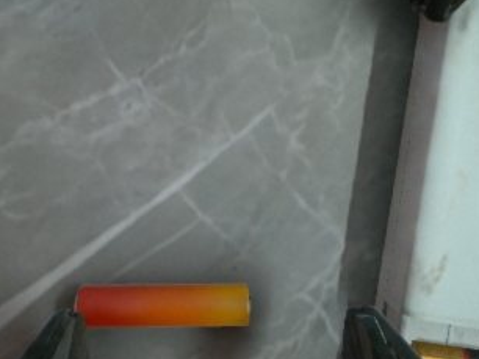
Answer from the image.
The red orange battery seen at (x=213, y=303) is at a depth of four inches.
